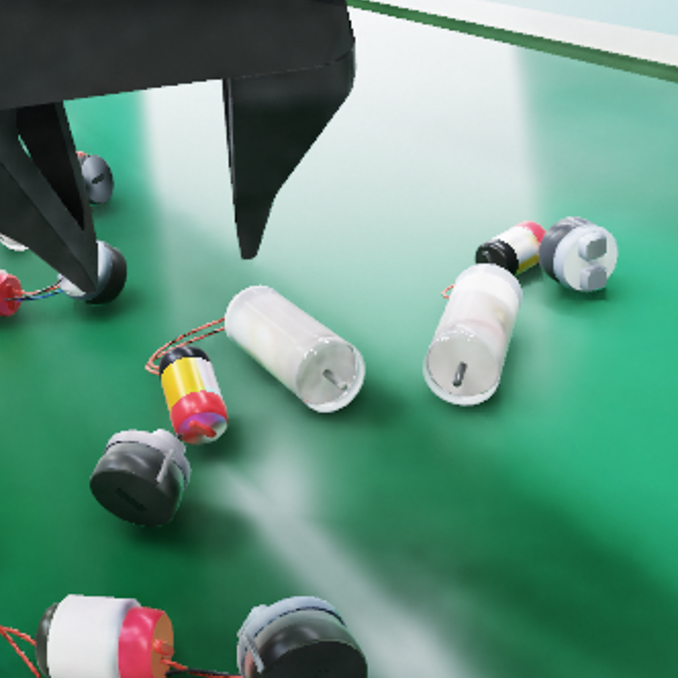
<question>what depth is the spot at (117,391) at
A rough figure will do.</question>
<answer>roughly 34 centimeters</answer>
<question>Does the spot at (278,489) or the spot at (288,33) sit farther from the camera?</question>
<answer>the spot at (278,489)</answer>
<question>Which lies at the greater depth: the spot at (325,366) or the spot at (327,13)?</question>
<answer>the spot at (325,366)</answer>
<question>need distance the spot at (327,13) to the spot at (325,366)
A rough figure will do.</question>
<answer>roughly 16 centimeters</answer>
